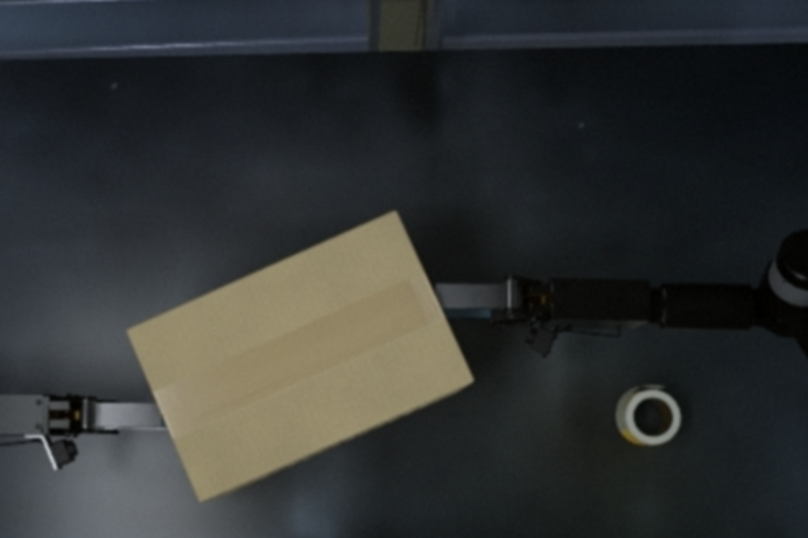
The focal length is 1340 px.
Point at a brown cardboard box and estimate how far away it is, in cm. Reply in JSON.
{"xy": [267, 375], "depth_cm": 127.9}
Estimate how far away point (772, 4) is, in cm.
173.9
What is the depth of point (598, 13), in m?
1.75
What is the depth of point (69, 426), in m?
1.31
